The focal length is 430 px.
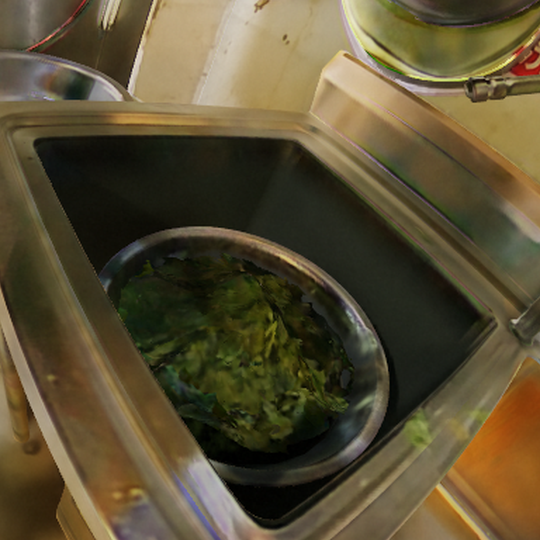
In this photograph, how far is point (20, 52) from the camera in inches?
29.73

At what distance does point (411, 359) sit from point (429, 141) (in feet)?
1.045

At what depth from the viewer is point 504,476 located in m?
0.492

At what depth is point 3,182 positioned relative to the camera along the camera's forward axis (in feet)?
0.966

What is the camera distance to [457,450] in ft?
0.961

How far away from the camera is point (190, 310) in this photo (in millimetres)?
463

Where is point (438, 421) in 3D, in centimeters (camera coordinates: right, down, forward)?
(13.3, 12.1, 30.9)

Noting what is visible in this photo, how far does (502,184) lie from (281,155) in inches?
13.23

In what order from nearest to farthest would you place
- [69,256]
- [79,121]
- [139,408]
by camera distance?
[139,408] → [69,256] → [79,121]

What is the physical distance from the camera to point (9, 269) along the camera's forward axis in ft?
0.792

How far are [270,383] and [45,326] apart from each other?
27.6 cm

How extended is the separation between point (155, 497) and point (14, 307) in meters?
0.136

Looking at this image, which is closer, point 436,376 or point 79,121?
point 79,121

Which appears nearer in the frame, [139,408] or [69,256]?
[139,408]

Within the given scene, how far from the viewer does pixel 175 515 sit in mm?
182

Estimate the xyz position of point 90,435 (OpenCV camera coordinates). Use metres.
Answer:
(-0.089, 0.085, 0.194)

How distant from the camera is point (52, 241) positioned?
0.939 feet

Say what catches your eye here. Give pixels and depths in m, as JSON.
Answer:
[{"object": "sink tap spout", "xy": [526, 85], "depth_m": 0.301}]
